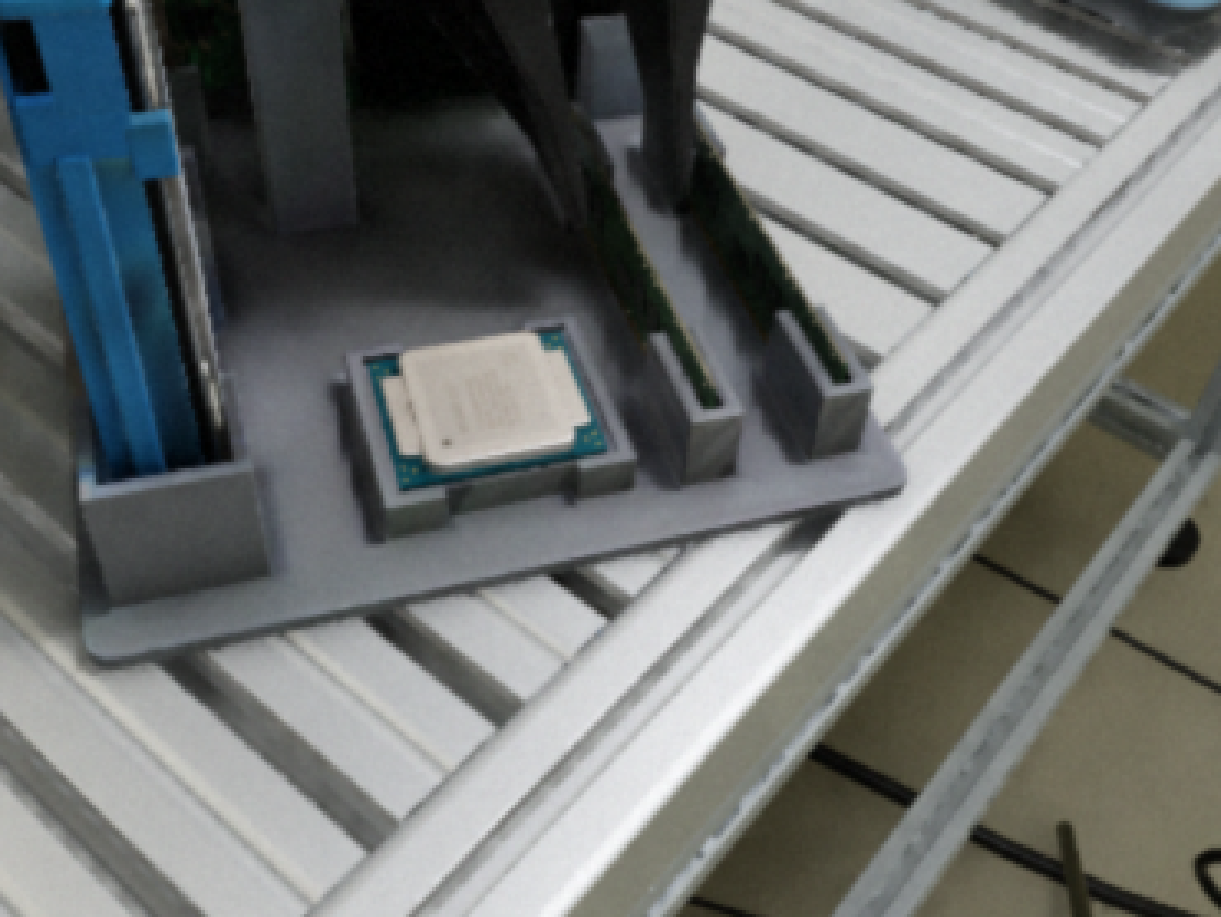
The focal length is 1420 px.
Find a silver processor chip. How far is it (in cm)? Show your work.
Location: (470, 417)
Edge pixels: (383, 425), (583, 387)
Span in the image = sqrt((583 - 383)^2 + (425 - 387)^2) = 204 px
Real span ≈ 5.2 cm
Distance = focal length * real span / span in the image = 1420 * 5.2 / 204 = 36.2 cm
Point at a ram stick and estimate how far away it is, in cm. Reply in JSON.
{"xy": [645, 282], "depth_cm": 39.0}
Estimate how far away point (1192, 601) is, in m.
1.33
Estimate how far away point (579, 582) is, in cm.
36.4
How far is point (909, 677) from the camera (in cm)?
124.0
